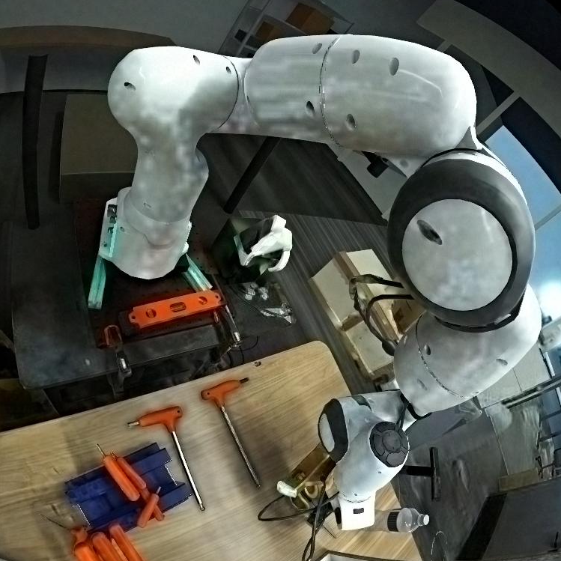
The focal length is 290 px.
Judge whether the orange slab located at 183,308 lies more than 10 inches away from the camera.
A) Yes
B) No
A)
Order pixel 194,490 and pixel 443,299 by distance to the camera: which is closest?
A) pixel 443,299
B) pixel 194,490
A)
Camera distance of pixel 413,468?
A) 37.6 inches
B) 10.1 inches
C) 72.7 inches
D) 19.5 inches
A)
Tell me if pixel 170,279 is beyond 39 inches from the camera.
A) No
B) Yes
A)
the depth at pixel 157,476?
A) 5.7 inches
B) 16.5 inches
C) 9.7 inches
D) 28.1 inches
B)
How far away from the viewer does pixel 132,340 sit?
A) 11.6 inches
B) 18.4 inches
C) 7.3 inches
B)
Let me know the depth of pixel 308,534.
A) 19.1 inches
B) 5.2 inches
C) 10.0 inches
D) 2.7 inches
A)
